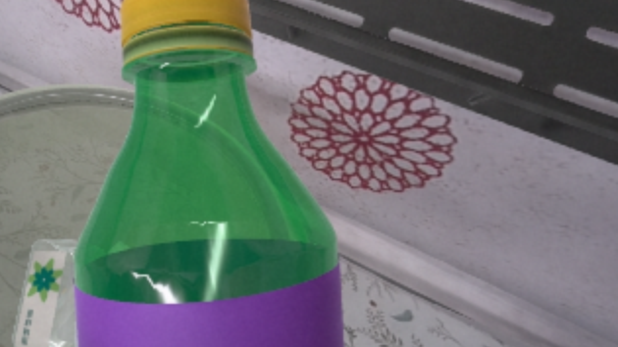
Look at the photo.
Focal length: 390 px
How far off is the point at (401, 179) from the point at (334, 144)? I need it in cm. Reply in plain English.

About 8.3 centimeters apart.

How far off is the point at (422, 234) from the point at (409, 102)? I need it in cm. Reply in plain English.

About 20.4 centimeters apart.

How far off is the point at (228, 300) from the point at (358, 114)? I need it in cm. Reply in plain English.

About 38.2 centimeters apart.

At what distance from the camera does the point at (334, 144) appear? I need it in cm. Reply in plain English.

Its depth is about 47.2 centimeters.

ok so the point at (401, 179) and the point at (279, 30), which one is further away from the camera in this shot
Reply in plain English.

The point at (401, 179) is more distant.

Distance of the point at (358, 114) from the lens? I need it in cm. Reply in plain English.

Around 43.0 centimeters.

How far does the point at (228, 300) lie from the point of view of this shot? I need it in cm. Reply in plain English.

6.0 centimeters from the camera.

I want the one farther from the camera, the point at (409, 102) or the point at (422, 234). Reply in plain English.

That would be the point at (422, 234).

